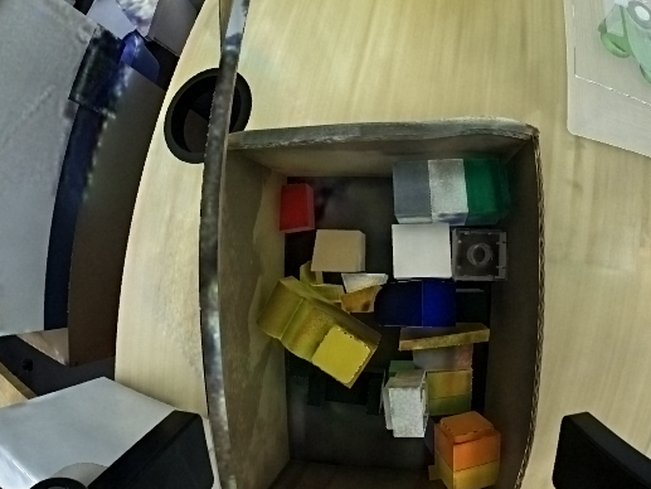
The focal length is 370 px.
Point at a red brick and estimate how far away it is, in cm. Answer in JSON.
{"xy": [300, 197], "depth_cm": 25.5}
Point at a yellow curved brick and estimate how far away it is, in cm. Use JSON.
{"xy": [346, 354], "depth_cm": 20.1}
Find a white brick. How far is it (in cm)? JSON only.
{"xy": [402, 392], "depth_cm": 19.2}
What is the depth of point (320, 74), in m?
0.28
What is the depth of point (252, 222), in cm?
21.5
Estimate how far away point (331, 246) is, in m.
0.23
